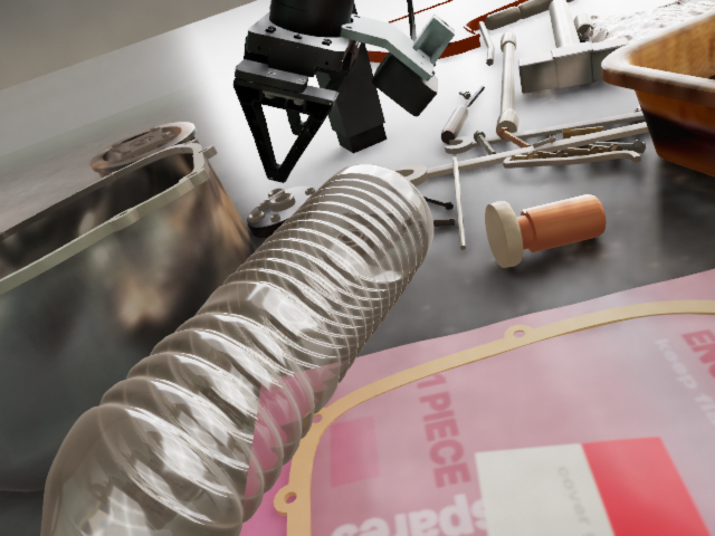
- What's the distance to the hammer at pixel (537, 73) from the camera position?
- It's 60.8 centimetres away.
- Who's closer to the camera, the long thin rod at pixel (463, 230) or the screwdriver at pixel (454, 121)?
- That would be the long thin rod.
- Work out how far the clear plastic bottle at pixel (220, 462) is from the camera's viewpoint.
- That's 23.2 centimetres.
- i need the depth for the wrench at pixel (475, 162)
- Roughly 51.0 centimetres from the viewpoint.
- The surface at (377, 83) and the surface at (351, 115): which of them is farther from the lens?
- That would be the surface at (351, 115).
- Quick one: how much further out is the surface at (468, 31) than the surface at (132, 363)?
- Just about 53.5 centimetres.
